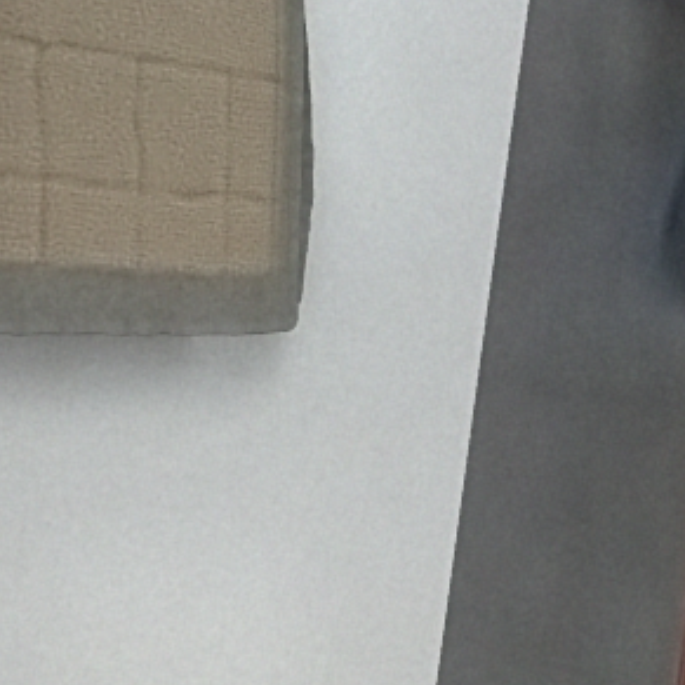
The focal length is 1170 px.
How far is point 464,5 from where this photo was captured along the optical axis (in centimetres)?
43.3

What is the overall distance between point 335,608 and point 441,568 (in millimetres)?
53

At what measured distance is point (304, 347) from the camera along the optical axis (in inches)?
15.64

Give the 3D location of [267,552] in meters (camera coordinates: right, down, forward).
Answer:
(-0.025, 0.071, 0.394)

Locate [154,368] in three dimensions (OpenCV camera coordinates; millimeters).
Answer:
(-58, 8, 359)

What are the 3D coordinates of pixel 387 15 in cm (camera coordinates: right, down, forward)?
(1.5, -11.2, 40.9)

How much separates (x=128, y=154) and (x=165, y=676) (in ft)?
0.548

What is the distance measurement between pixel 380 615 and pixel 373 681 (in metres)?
0.025

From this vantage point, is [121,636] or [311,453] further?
[311,453]

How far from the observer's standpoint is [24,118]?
295 millimetres

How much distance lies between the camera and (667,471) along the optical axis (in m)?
1.979

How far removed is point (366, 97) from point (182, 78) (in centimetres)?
9.6

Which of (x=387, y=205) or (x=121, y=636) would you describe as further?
(x=387, y=205)

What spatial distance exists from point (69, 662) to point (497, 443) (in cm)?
137.3

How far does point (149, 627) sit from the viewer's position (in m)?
0.365

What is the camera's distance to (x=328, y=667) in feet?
1.364

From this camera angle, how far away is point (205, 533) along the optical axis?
37.7 cm

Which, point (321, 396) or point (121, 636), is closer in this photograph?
point (121, 636)

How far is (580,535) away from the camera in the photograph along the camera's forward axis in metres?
1.833

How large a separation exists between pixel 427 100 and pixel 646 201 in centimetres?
152.7

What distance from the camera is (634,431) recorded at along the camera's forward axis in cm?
190.7
